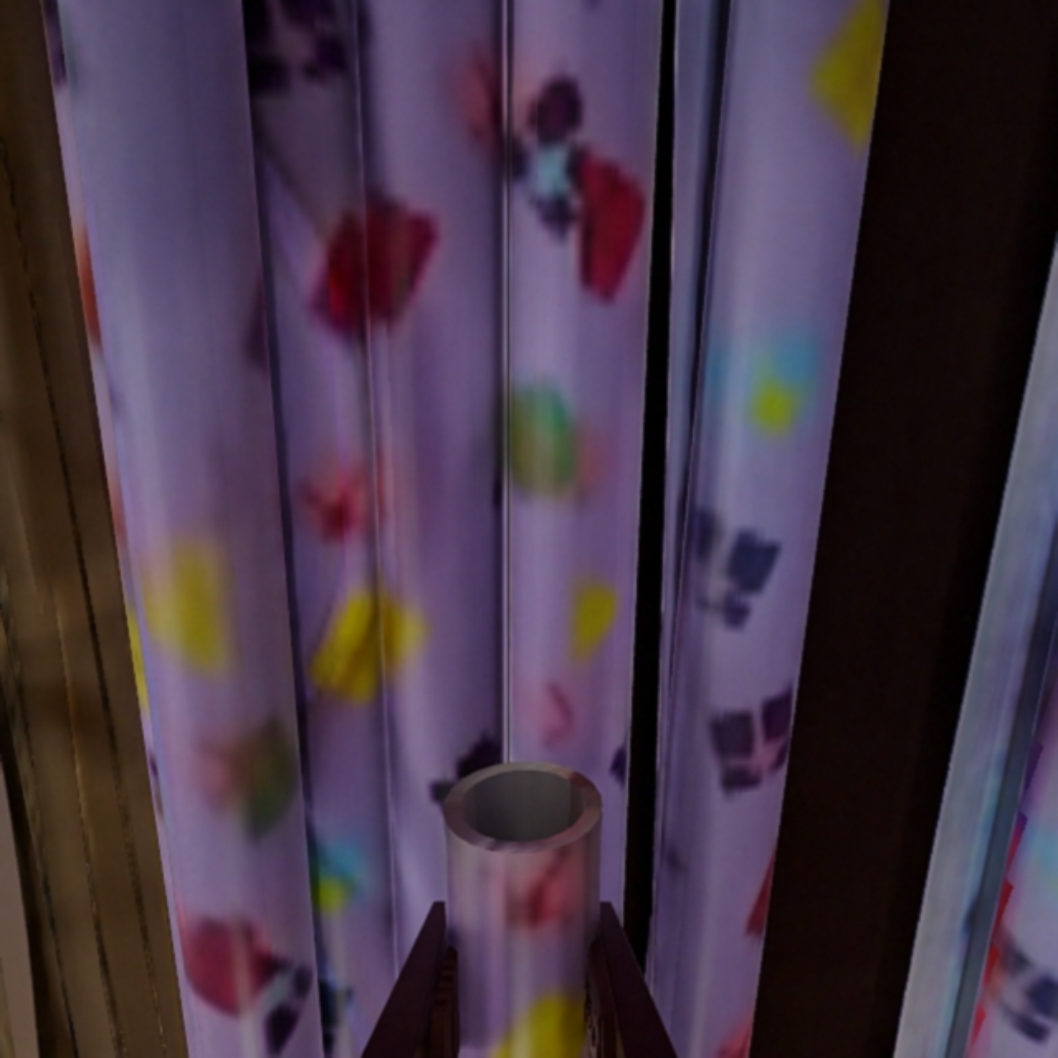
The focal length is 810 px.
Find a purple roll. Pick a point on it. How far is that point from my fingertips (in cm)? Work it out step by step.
Where the fingertips would meet: at (522, 959), depth: about 16.4 cm
Purple roll: at (412, 96), depth: about 14.7 cm
Ahead = object depth - fingertip depth = 14.7 - 16.4 = -1.7 cm
Right of the fingertips: about -2.0 cm
Down from the fingertips: about -16.6 cm
Straight-line distance = sqrt(ahead^2 + right^2 + down^2) = sqrt((-1.7)^2 + (-2.0)^2 + (-16.6)^2) = 16.8 cm
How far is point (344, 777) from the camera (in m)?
0.19
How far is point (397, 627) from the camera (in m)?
0.18
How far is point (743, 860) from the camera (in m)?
0.19
